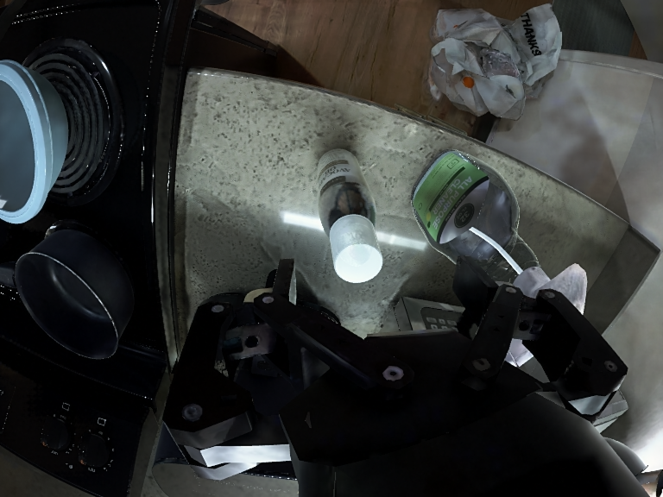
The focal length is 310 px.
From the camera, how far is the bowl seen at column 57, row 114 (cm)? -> 20.9 cm
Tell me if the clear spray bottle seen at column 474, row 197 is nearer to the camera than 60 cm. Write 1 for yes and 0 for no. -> 1
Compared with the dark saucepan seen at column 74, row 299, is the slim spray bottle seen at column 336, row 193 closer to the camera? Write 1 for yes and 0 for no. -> 1
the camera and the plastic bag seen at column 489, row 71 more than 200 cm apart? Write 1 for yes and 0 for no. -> 0
